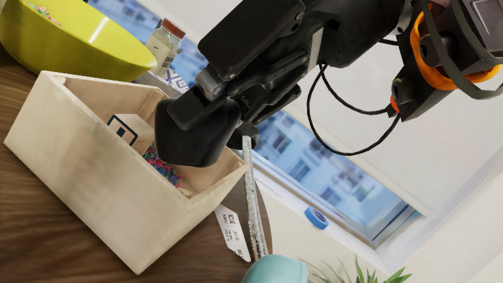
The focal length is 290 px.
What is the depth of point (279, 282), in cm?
18.2
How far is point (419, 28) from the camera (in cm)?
20.9
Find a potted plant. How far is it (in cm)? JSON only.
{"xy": [395, 276], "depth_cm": 99.2}
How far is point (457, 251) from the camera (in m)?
1.11
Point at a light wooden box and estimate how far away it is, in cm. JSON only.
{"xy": [83, 179], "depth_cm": 18.7}
